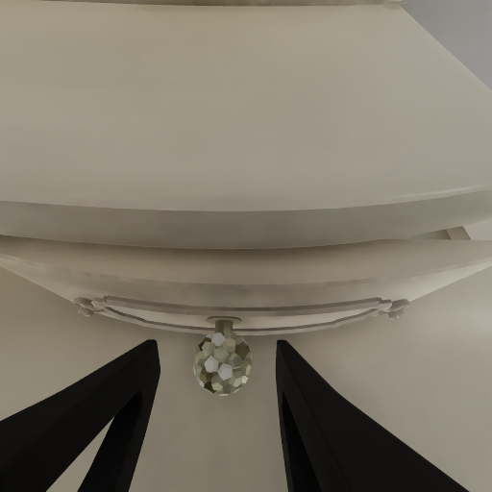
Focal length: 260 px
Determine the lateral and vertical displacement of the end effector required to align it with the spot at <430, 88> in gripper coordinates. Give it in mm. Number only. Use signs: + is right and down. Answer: (71, -84)
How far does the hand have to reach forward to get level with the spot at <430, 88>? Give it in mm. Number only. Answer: 28
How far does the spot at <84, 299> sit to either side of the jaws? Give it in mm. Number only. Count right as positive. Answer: -56
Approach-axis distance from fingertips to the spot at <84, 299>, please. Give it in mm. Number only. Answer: 22
